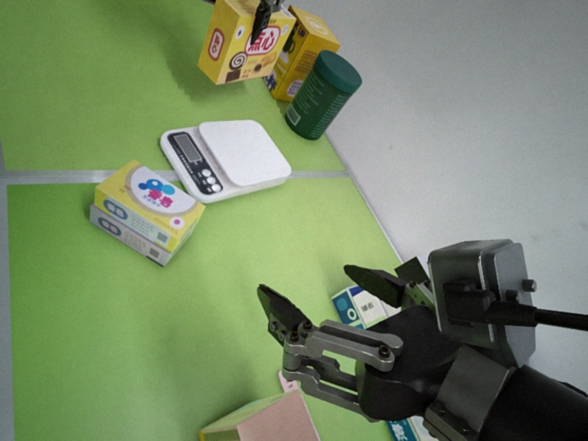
Range to the green canister near (340, 80)?
Answer:
Approx. 0.569 m.
For the white kitchen scale near (237, 144) and pixel (428, 329), how much farther from the camera is the first?
Answer:
Approx. 0.330 m.
What's the distance to the green tin near (322, 98) from the camera position?
Answer:
Approx. 0.602 m.
Report the depth value at pixel (218, 69).
Answer:
Approx. 0.477 m.
Is the camera more than 0.9 m away from pixel (256, 172)? True or false?
Answer:
False.
In terms of depth, which comes first from the camera: pixel (400, 269) or pixel (476, 364)?
Answer:
Pixel (476, 364).
What distance separates pixel (455, 371) from the camera?
Answer:
Approx. 0.134 m.
